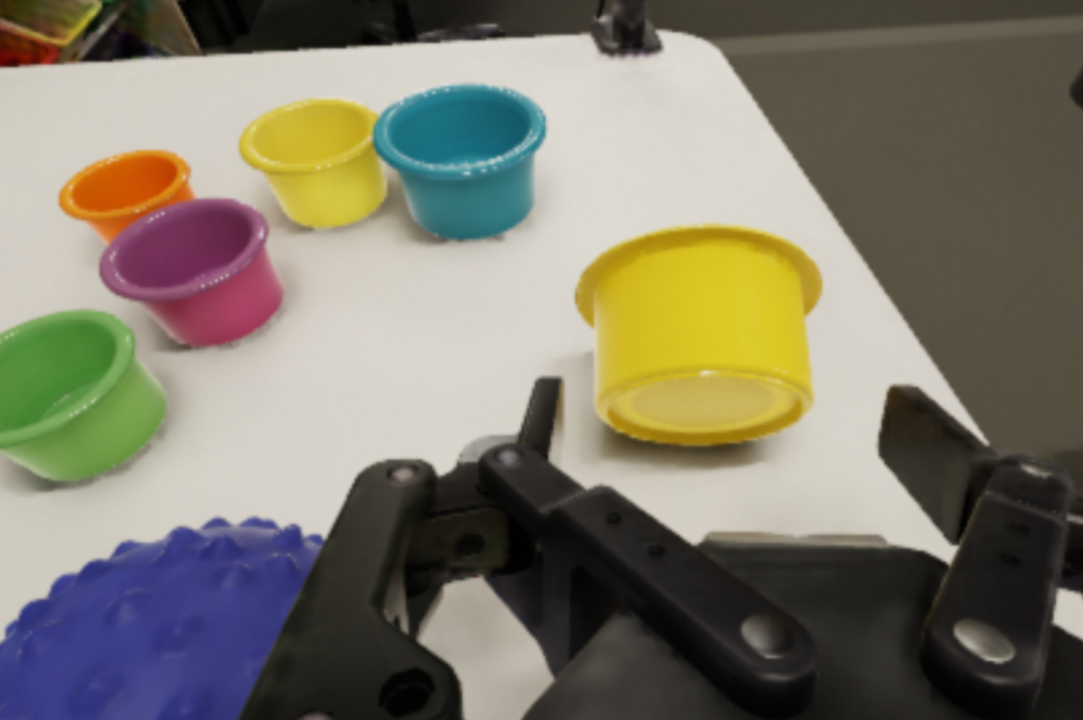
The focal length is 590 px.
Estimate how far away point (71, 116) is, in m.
0.359
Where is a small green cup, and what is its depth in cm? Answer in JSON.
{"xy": [71, 374], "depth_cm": 22.2}
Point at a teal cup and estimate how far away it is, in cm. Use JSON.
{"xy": [479, 192], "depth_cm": 27.0}
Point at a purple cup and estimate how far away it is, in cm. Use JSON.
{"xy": [167, 261], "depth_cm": 25.2}
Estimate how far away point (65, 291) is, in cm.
26.5
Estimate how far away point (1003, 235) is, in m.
1.251
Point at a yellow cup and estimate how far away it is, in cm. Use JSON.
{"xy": [721, 302], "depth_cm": 17.1}
